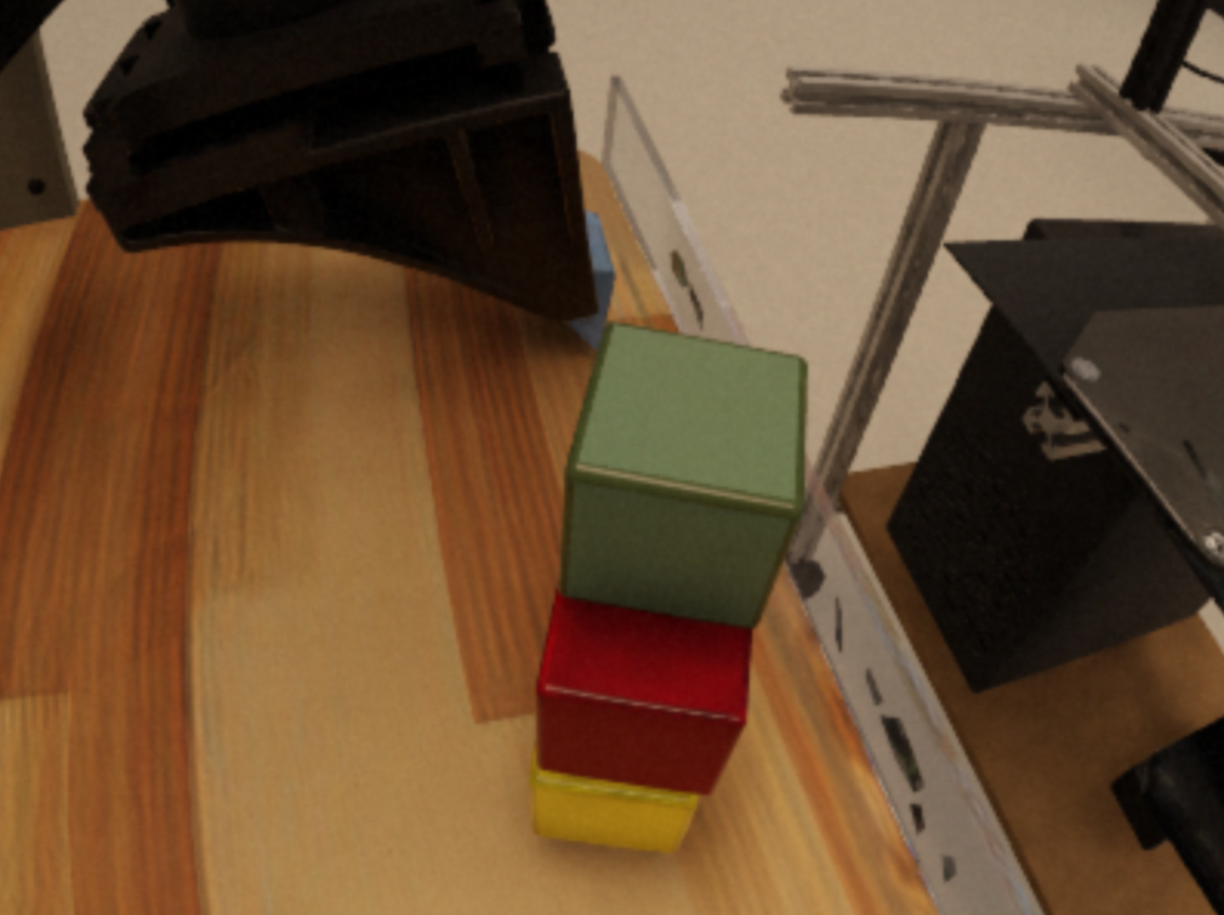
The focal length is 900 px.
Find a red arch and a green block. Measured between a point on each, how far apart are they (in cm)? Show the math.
Red arch: pixel (615, 713), depth ≈ 11.8 cm
Green block: pixel (658, 411), depth ≈ 11.4 cm
Offset across the image ≈ 4.1 cm
Depth offset = 11.8 - 11.4 = 0.4 cm
Straight-line distance = √(offset across the image² + depth offset²) = √(4.1² + 0.4²) = 4.1 cm
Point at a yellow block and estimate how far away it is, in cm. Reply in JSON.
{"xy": [562, 808], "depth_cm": 14.3}
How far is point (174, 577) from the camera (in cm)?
17.4
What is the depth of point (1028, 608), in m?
0.546
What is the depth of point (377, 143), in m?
0.154
